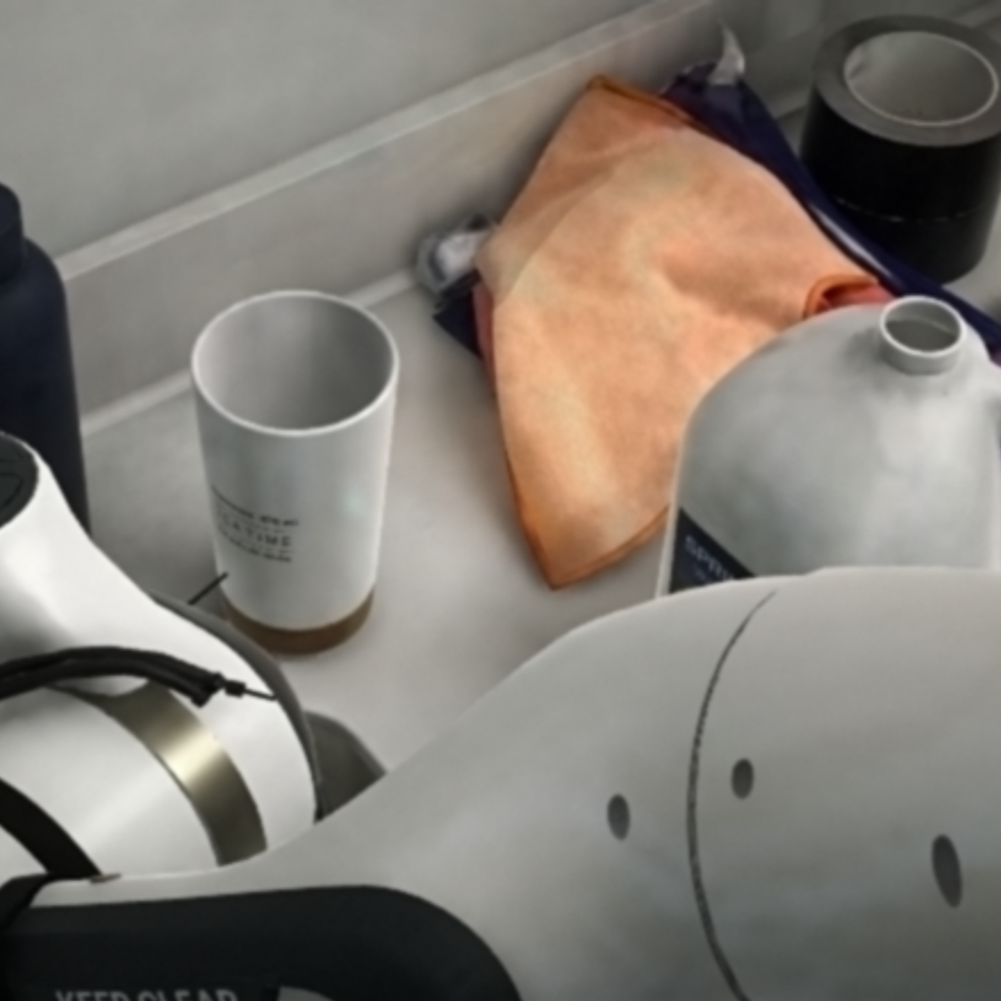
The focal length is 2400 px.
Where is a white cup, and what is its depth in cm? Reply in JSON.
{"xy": [294, 437], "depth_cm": 100.6}
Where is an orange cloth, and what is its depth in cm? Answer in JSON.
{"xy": [713, 240], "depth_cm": 119.5}
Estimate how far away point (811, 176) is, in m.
1.29
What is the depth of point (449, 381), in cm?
125.6
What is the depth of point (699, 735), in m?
0.52
